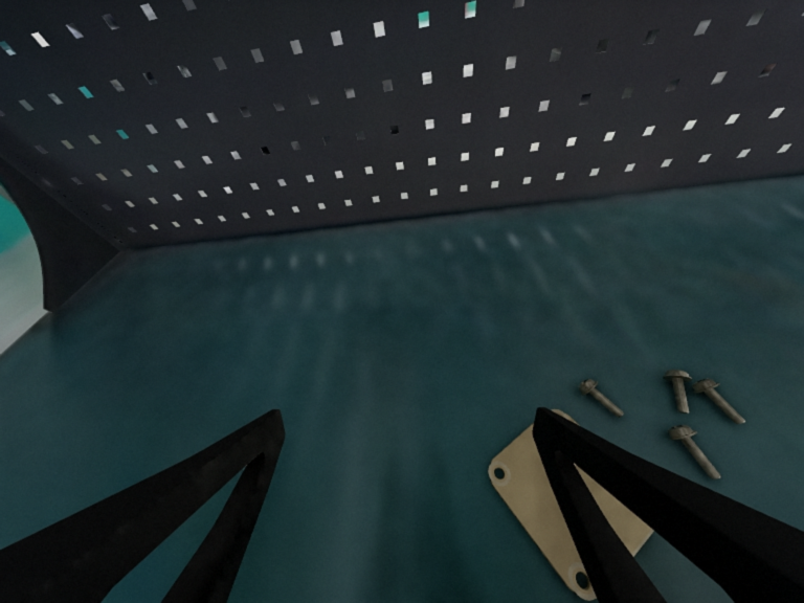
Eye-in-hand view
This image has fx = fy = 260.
Q: Where does the bolt at x=682, y=432 sit, left or right, with respect to the gripper?
A: Right.
Q: My fingers vs point x=344, y=432: how far apart, left to right?
A: 0.045 meters left.
Q: Report the horizontal and vertical correction that brings the gripper in line with point x=399, y=444.
A: 0.005 meters left and 0.078 meters down.
Q: In the approach direction, what's the distance between the fingertips and the bolt at x=682, y=432?
A: ~0.039 meters.
Q: How far must the end effector travel sideways and vertically to aim directly at point x=492, y=250?
A: 0.099 meters right and 0.034 meters up.
Q: Along the gripper's pointing direction, would point x=399, y=444 lie beyond a 0.023 meters advance? Return a boolean.
A: True
Q: I'd like the distance from the camera to point x=492, y=250.
A: ~0.293 meters.
